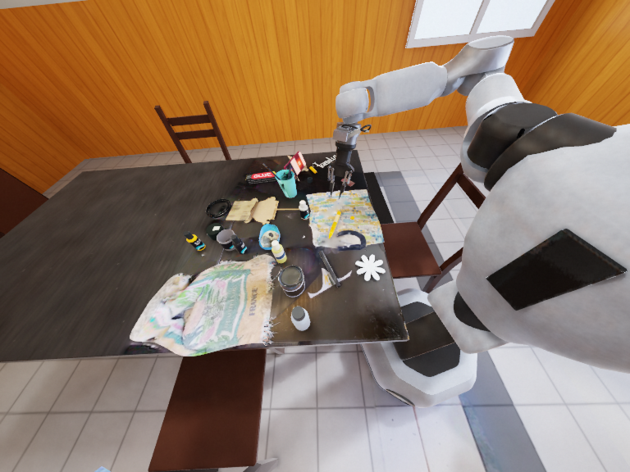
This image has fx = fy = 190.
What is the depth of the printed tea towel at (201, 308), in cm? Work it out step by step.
Real size ≈ 40.4 cm
Endpoints: (137, 321), (272, 296)
Size in pixels = √((272 - 137)² + (321 - 296)²) = 137 px
Depth = focal length × real size / size in pixels = 190 × 40.4 / 137 = 56.0 cm
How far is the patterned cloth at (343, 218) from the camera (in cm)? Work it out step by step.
Real size ≈ 27.0 cm
Endpoints: (310, 223), (376, 215)
Size in pixels = √((376 - 310)² + (223 - 215)²) = 66 px
Depth = focal length × real size / size in pixels = 190 × 27.0 / 66 = 77.7 cm
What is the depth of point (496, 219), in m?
0.299
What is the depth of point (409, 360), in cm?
89.2
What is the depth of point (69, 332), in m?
0.565
